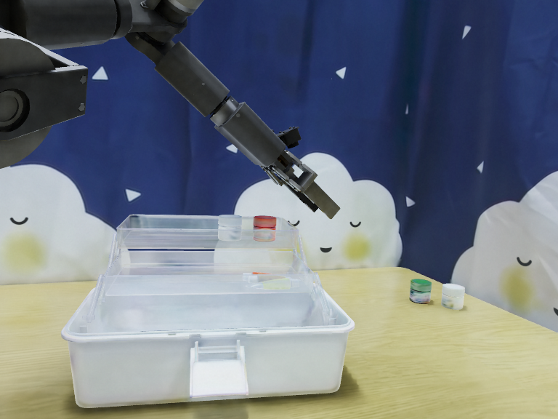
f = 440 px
Based on this photo, what's the distance between the white capped paint jar at pixel (457, 301) and the green capped paint jar at pixel (418, 300)? Use m. Format: JSON Answer: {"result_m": 0.058}
Range to the white capped paint jar at pixel (457, 301)? Use m. Format: JSON Answer: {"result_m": 0.687}
I'd like to know which is nearer the camera: the spot at pixel (438, 369) or the green capped paint jar at pixel (418, 300). Format: JSON Answer: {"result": "spot at pixel (438, 369)"}
How far is the spot at pixel (378, 273) from where the picture was taken? Use m. Format: JSON Answer: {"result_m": 0.886}
The spot at pixel (78, 100) is how far from the camera? Use m. Format: JSON Answer: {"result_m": 0.274}
which one is more distant the spot at pixel (224, 388) or the spot at pixel (319, 364)
Format: JSON Answer: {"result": "spot at pixel (319, 364)"}
What's the camera's distance to the spot at pixel (46, 105)? Use m. Format: JSON Answer: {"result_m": 0.253}
